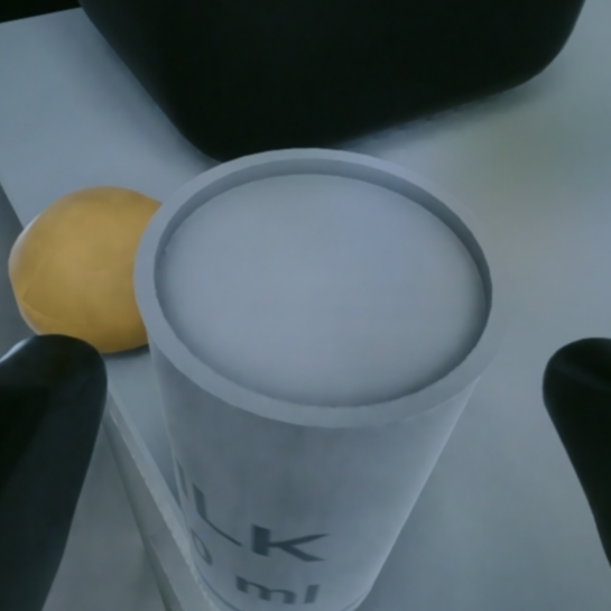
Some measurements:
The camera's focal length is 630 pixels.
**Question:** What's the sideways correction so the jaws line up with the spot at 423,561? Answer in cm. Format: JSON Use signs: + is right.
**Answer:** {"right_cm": 2.8}

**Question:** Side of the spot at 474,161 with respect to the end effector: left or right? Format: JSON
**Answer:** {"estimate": "right"}

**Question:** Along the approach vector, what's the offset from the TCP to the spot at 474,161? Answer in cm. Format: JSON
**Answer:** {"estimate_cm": 17.2}

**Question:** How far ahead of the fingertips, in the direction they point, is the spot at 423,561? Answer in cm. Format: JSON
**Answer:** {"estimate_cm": 1.9}

